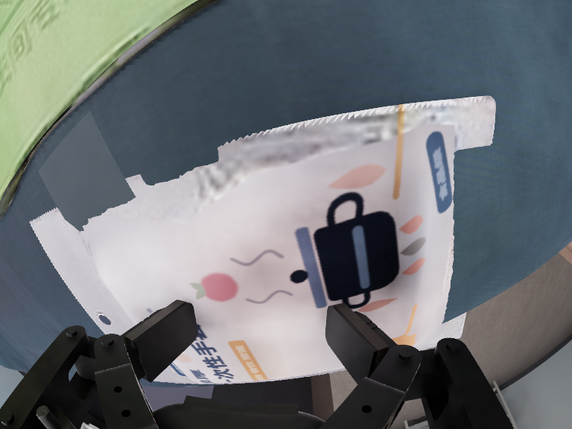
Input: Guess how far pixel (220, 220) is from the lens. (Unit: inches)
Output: Its depth is about 3.7 in.
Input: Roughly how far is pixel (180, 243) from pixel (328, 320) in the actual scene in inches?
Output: Best guess: 2.8 in.
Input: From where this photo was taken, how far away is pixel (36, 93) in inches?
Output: Around 2.8 in.
